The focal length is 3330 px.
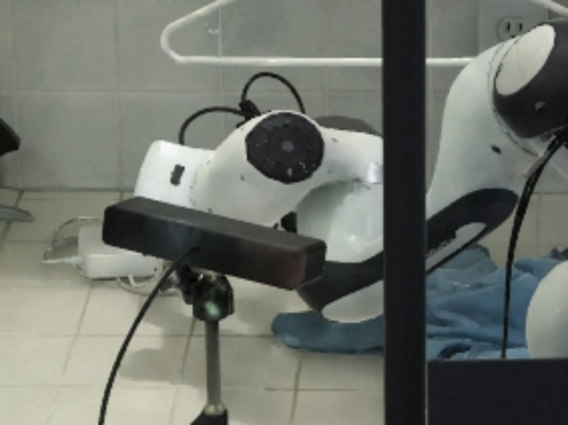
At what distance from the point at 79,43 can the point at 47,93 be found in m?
0.07

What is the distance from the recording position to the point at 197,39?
3.48 meters

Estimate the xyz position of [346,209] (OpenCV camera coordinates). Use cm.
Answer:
(5.6, -0.3, 299.9)

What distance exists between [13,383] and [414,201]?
1.04m

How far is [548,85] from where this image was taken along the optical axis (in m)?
2.65

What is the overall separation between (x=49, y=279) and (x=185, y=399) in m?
0.31

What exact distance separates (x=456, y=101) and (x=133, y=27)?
2.278 feet

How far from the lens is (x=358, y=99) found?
3498 millimetres

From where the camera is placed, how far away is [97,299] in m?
3.31

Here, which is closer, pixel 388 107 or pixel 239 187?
pixel 388 107

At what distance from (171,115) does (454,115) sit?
70.5 cm

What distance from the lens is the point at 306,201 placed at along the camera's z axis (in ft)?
9.92

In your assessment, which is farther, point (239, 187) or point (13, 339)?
point (13, 339)

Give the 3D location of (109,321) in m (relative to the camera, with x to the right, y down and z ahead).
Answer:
(-0.171, 0.107, 3.259)

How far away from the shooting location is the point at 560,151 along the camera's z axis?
2686mm

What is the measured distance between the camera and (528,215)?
136.58 inches

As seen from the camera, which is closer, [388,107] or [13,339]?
[388,107]

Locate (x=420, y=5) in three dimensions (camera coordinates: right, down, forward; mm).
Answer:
(86, -132, 2118)

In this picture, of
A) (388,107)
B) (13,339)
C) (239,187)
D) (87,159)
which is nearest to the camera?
(388,107)

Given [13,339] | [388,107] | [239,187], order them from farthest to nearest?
1. [13,339]
2. [239,187]
3. [388,107]

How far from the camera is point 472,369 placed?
216.7cm

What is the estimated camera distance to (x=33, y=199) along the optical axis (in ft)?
11.62

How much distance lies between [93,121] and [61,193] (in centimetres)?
8.7
